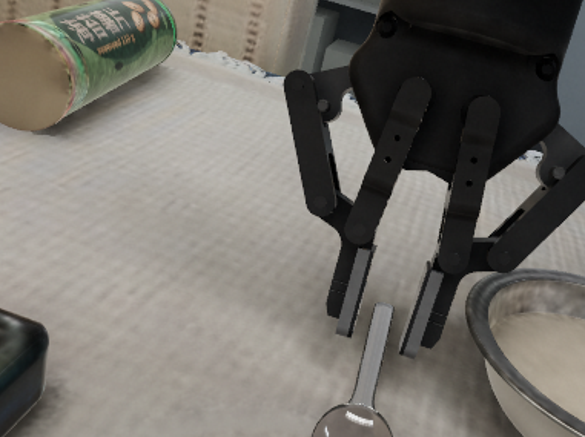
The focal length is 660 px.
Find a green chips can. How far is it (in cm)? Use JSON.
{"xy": [97, 28], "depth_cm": 46.2}
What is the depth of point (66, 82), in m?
0.41
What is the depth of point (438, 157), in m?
0.26
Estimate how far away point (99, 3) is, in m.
0.50
